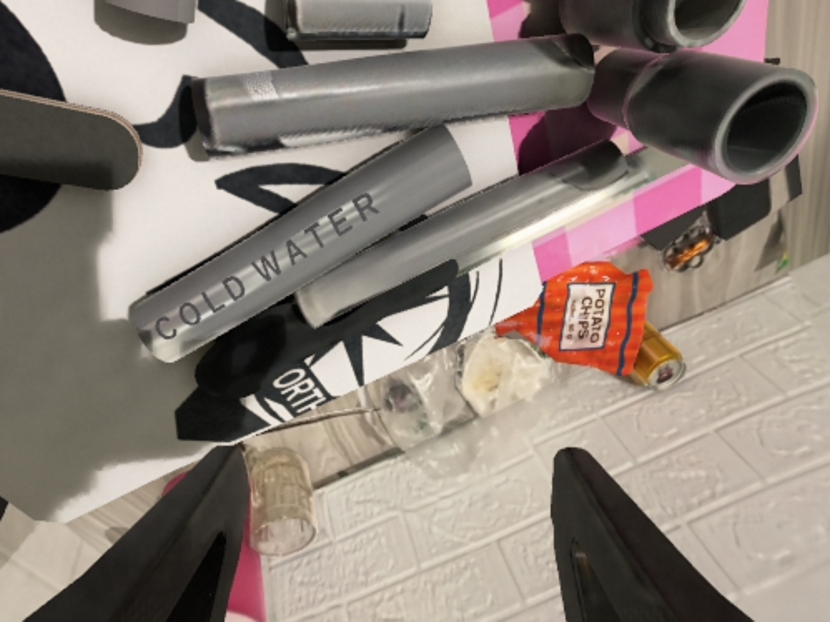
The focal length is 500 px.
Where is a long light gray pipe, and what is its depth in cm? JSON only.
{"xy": [484, 227], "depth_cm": 22.2}
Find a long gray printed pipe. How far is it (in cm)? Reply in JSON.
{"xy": [178, 330], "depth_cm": 20.7}
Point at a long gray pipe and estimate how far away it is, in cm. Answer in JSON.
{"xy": [519, 64], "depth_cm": 18.3}
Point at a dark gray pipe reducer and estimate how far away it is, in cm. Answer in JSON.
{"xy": [672, 93], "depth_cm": 17.2}
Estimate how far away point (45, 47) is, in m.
0.171
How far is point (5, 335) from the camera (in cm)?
22.3
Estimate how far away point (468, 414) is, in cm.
73.2
